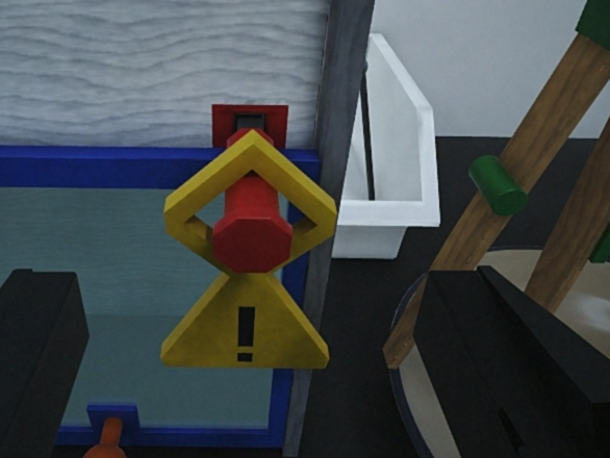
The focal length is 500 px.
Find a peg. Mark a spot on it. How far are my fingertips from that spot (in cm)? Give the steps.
Where the fingertips would meet: pixel (250, 303), depth ≈ 11.0 cm
Peg: pixel (265, 232), depth ≈ 11.7 cm
Ahead = object depth - fingertip depth = 11.7 - 11.0 = 0.7 cm
Right of the fingertips ≈ 0.4 cm
Down from the fingertips ≈ -1.5 cm
Distance = √(ahead² + right² + down²) = √(0.7² + 0.4² + (-1.5)²) = 1.7 cm
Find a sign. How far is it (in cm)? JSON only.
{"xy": [207, 337], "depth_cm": 17.5}
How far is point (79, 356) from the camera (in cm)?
10.6
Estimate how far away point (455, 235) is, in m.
0.175
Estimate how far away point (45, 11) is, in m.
0.140
